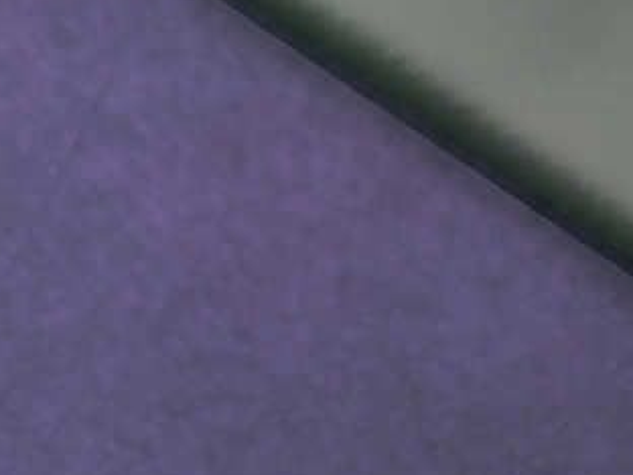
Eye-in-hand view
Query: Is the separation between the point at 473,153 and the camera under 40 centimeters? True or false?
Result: True
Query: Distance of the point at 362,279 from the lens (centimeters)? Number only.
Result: 17.1
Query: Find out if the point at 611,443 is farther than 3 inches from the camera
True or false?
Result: True
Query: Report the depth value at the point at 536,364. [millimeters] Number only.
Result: 170
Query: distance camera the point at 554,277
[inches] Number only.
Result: 6.5
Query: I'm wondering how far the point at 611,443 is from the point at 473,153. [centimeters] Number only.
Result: 4.4
